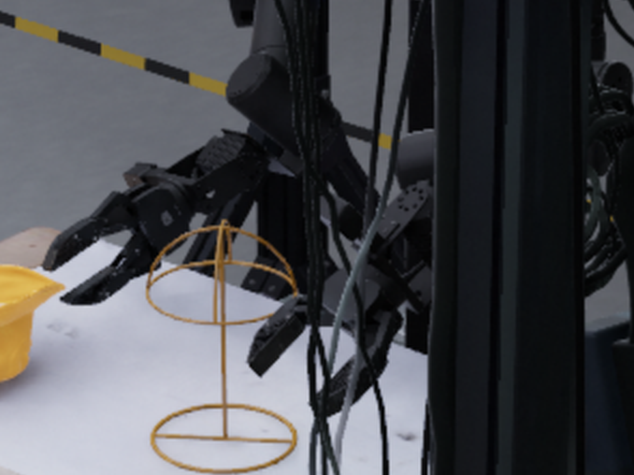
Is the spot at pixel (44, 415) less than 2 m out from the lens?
no
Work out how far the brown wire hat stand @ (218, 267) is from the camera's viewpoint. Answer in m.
4.02
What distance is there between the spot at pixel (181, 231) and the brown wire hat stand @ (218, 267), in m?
0.35
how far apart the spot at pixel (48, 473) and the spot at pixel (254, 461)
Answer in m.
0.22
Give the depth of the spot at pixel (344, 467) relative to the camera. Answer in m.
4.11
